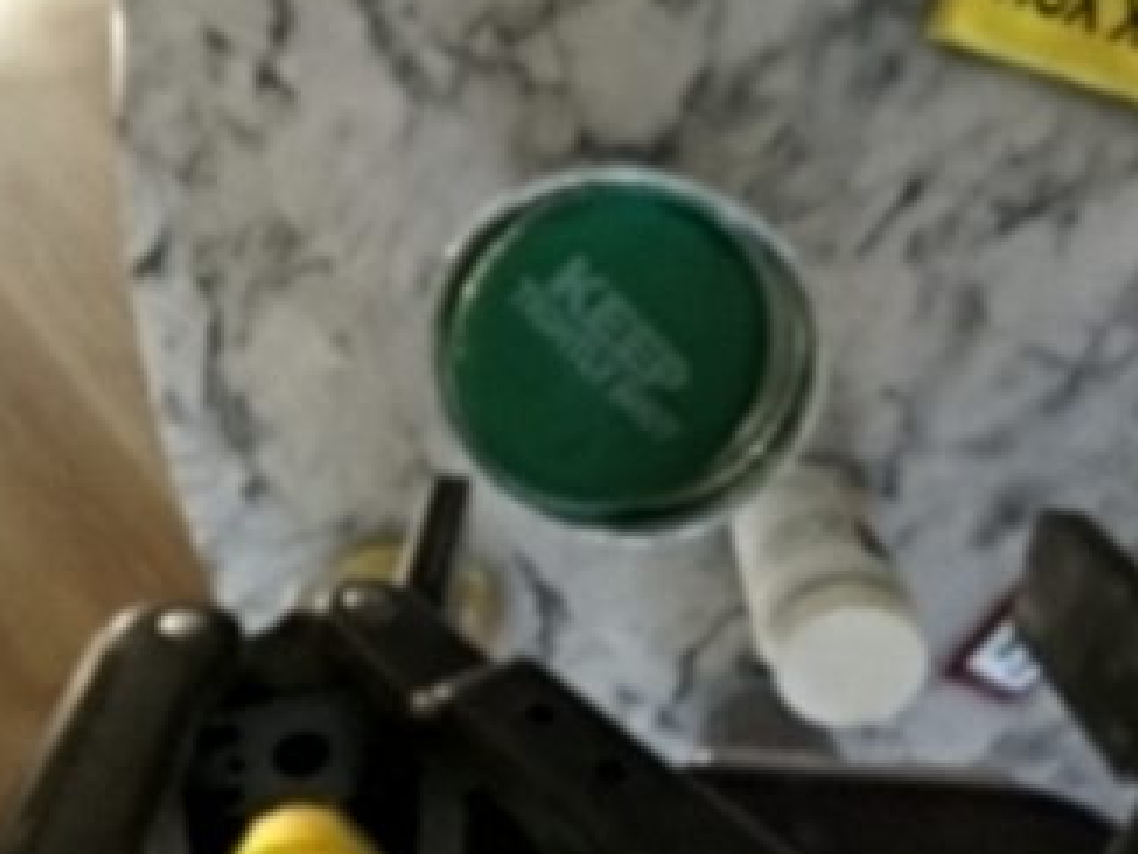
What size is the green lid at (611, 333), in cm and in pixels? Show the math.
Physical size ≈ 8.3 cm
Edge pixels: (611, 185), (611, 511)
Apparent size = 511 − 185 = 326 px
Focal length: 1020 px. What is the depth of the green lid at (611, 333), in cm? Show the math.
Depth = focal length × physical size ÷ apparent size = 1020 × 8.3 ÷ 326 = 26.0 cm
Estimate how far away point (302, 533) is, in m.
0.414
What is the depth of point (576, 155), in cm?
34.4
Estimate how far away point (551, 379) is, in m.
0.249
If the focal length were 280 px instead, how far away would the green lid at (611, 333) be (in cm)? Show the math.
Depth = focal length × physical size ÷ apparent size = 280 × 8.3 ÷ 326 = 7.1 cm
